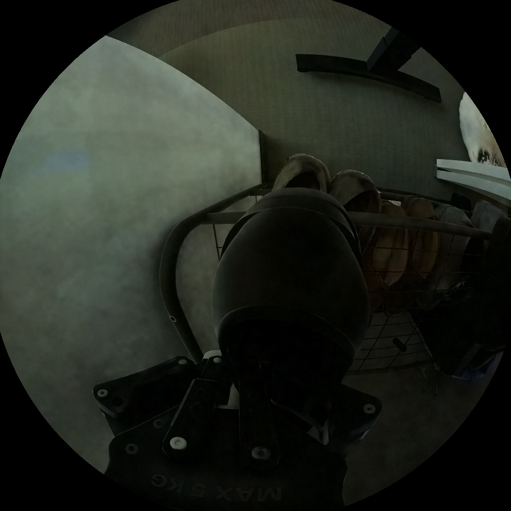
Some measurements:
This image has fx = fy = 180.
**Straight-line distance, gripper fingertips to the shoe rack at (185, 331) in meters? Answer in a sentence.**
The shoe rack at (185, 331) is located 0.053 meters from the end effector's fingertips.

